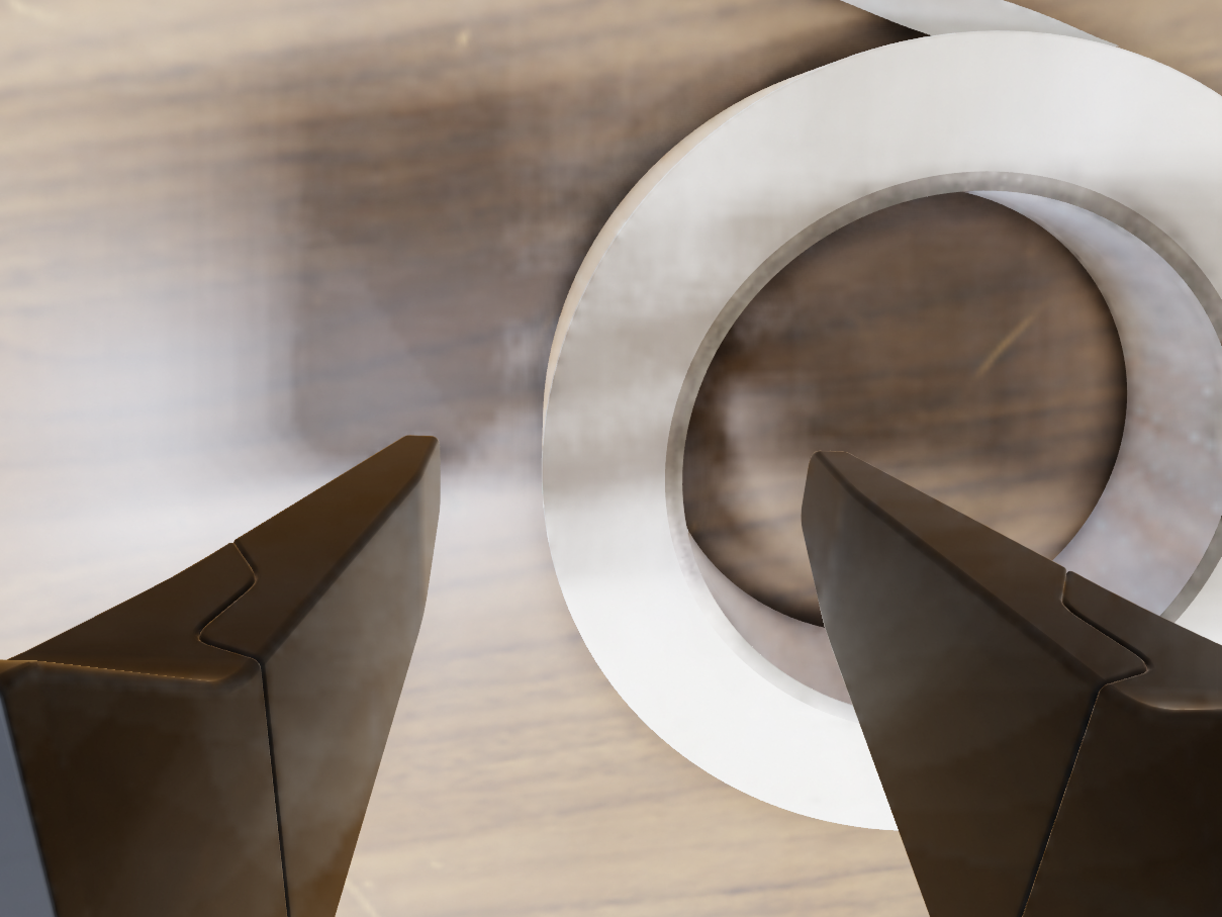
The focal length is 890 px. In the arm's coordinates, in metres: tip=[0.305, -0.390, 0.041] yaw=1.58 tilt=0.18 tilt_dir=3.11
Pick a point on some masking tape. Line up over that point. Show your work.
Masking tape: at (663, 311)
Where the gripper would land: (616, 456)
Error right in the picture ≈ 0.005 m
Error up in the picture ≈ 0.020 m
Picture right, in the arm's axes = (cos(yaw), sin(yaw)) = (cos(1.58), sin(1.58)) = (-0.009, 1.000)
Picture up, in the arm's axes = (-sin(yaw), cos(yaw)) = (-1.000, -0.009)
Move = error right * picture right + error up * picture up = 0.005 * (-0.009, 1.000) + 0.020 * (-1.000, -0.009) = (-0.020, 0.005) m
Target = tip + move = (0.305, -0.390) + (-0.020, 0.005) = (0.285, -0.385) m
Length of the move = sqrt((-0.020)^2 + 0.005^2) = 0.021 m
Lined up already (within 0.02 m)? 0.021 >= 0.02, so no
